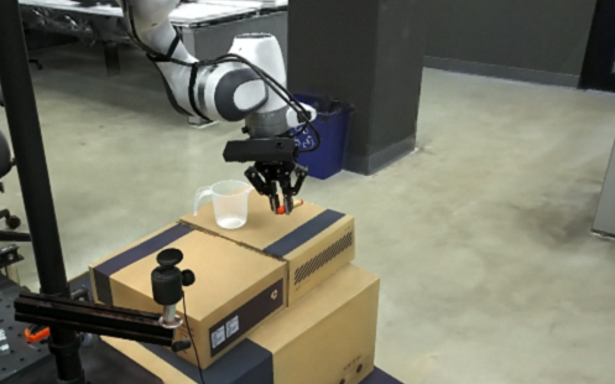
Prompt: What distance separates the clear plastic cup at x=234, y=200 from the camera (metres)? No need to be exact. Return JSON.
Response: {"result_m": 1.3}

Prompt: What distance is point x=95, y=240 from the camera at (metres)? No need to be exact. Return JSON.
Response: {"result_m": 2.7}

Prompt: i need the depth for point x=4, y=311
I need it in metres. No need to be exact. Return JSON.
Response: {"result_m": 0.9}

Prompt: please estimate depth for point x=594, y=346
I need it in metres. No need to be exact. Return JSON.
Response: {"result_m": 2.2}

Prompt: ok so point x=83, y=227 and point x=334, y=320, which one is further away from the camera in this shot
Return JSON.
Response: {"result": "point x=83, y=227"}

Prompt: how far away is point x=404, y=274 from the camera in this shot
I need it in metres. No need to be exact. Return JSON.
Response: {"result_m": 2.6}

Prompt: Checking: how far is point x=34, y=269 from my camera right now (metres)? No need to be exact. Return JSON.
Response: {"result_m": 2.5}

